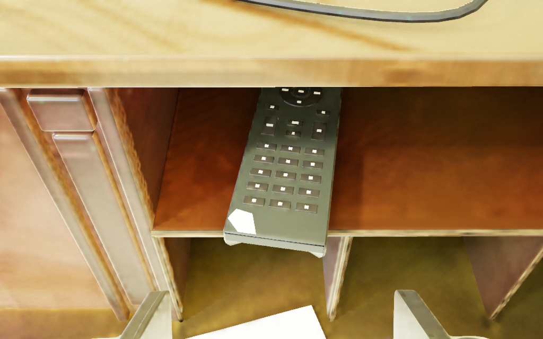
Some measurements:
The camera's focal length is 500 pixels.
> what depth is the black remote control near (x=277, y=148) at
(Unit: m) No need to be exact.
About 0.28 meters.
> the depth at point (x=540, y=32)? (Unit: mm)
About 195 millimeters.
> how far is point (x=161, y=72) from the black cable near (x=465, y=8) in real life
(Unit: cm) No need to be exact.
About 12 centimeters.
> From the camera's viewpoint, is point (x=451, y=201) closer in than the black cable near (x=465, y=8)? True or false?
False.
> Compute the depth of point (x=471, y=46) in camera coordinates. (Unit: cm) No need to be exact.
About 19 centimeters.
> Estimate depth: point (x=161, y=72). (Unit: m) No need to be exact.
About 0.19 meters.
